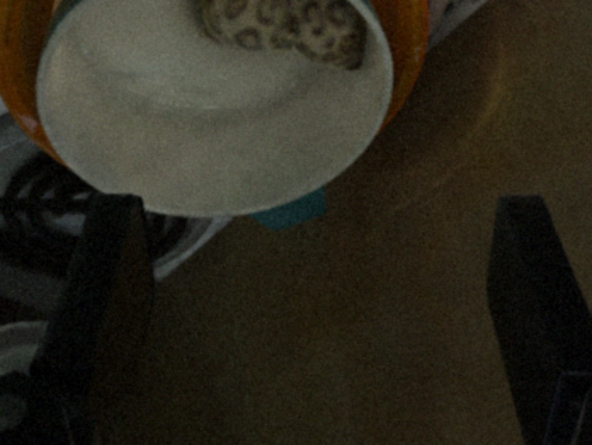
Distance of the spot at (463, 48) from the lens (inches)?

about 15.1 in

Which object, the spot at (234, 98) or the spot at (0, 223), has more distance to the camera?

the spot at (0, 223)

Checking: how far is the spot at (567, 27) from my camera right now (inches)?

about 13.4 in

